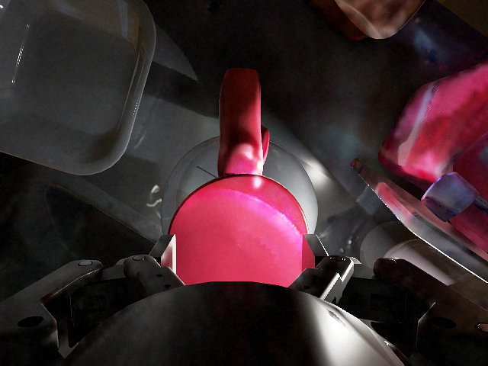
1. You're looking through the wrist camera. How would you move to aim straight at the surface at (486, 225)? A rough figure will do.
15cm to the right, 1cm up
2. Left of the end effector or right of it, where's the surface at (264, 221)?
Right
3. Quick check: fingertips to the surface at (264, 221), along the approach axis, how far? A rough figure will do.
2cm
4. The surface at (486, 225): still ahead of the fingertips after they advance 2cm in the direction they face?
Yes
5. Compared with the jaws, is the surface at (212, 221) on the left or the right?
Left
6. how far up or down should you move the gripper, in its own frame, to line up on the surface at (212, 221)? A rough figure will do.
1cm up
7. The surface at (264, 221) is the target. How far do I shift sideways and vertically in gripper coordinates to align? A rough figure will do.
1cm to the right, 1cm up
